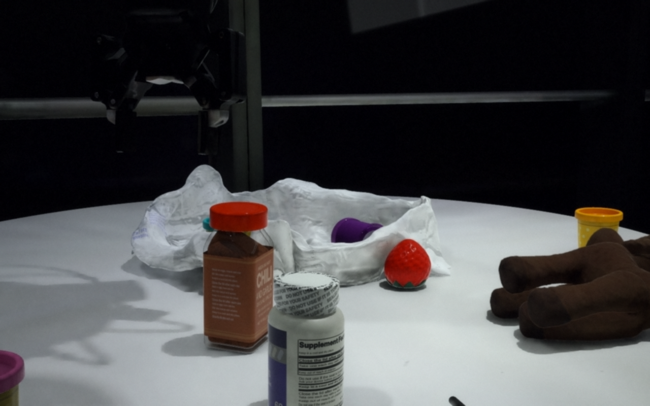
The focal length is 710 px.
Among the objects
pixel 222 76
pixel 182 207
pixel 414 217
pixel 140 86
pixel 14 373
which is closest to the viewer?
pixel 14 373

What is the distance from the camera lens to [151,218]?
0.800m

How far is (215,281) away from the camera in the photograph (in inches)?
20.85

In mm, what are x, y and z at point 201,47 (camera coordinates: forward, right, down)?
(593, -103, -130)

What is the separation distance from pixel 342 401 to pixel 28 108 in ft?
3.499

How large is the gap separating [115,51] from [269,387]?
0.351 metres

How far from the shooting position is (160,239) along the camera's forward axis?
785 millimetres

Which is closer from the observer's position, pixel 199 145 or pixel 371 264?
pixel 199 145

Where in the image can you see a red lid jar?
[232, 324]

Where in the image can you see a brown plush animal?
(603,307)

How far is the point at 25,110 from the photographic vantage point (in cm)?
129.4

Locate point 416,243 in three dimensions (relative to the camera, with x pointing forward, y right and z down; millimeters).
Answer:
(702, 90, 40)

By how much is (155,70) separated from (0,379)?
1.067ft

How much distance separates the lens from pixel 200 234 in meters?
0.706

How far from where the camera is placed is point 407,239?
70.5 centimetres

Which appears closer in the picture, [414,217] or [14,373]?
[14,373]

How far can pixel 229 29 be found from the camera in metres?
0.576

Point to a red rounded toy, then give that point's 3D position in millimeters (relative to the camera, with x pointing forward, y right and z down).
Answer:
(407, 263), at (688, 80, 59)

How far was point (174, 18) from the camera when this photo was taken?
59.3 centimetres

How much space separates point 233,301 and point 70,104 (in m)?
0.930
